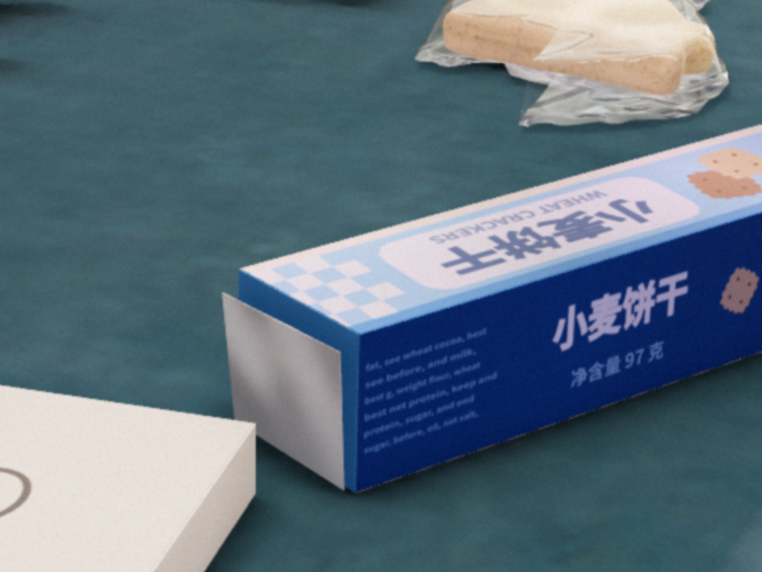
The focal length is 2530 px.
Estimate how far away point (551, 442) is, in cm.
73.7
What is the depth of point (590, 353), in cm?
74.5
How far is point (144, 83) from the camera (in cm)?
100.8
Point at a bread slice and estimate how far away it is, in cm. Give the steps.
Pixel: (585, 16)
Edge pixels: (431, 31), (710, 31)
Apparent size = 710 − 431 = 279 px
Physical size ≈ 11.3 cm
Distance = focal length × physical size / apparent size = 2530 × 11.3 / 279 = 102.5 cm
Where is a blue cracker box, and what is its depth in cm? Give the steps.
Pixel: (567, 255)
Edge pixels: (523, 190), (584, 413)
Apparent size = √((584 − 523)² + (413 − 190)²) = 231 px
Physical size ≈ 7.4 cm
Distance = focal length × physical size / apparent size = 2530 × 7.4 / 231 = 81.0 cm
